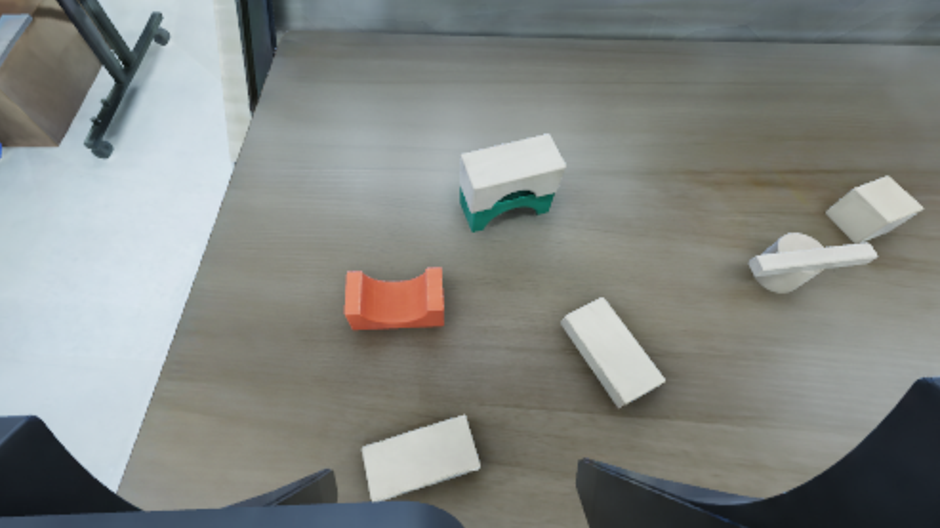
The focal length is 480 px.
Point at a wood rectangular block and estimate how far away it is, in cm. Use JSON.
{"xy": [597, 340], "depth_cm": 28.6}
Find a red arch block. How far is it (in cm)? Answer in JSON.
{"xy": [408, 300], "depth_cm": 30.6}
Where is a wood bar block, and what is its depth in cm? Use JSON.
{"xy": [839, 260], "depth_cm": 28.0}
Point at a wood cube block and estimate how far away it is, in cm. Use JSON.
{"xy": [866, 210], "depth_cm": 31.6}
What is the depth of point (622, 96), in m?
0.41
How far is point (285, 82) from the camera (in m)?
0.43
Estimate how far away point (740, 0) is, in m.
0.43
